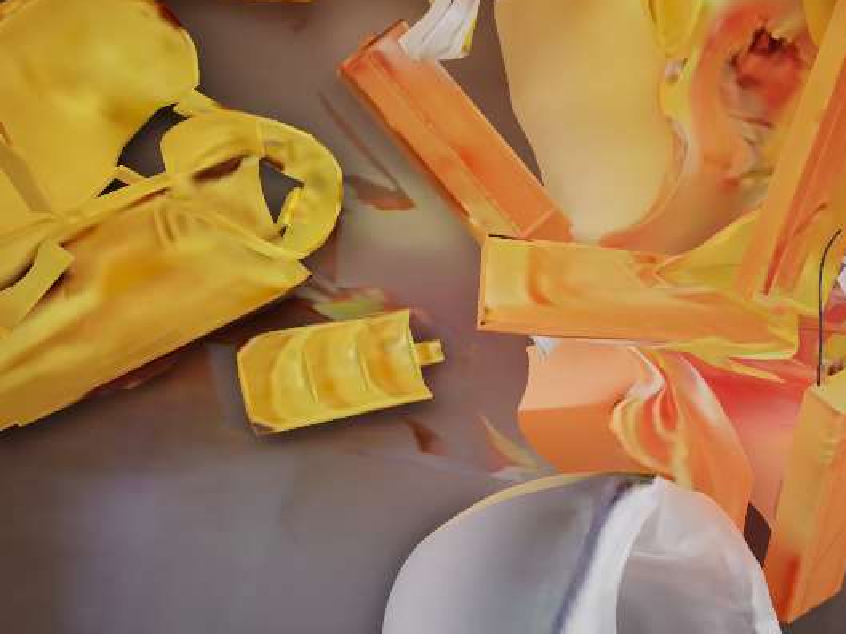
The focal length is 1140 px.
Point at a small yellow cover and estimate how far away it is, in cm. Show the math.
Pixel: (301, 359)
Opposite edges: (240, 389), (439, 344)
Apparent size = sqrt((439 - 240)^2 + (389 - 344)^2) = 204 px
True size: about 7.5 cm
Distance = focal length * true size / apparent size = 1140 * 7.5 / 204 = 41.9 cm
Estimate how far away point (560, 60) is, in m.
0.44
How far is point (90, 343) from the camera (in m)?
0.37
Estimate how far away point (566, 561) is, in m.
0.34
